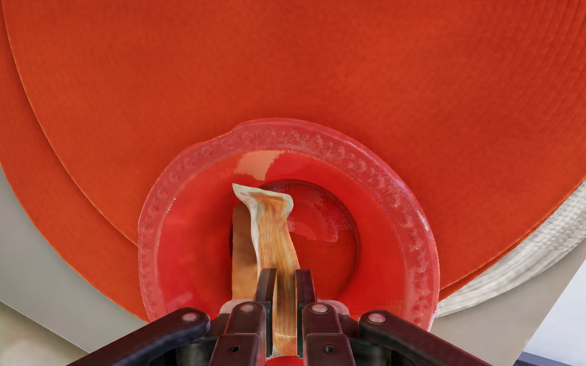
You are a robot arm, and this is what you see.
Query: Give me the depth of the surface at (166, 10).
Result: 8.7 in
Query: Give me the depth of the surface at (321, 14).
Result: 8.0 in
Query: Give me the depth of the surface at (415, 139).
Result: 8.1 in
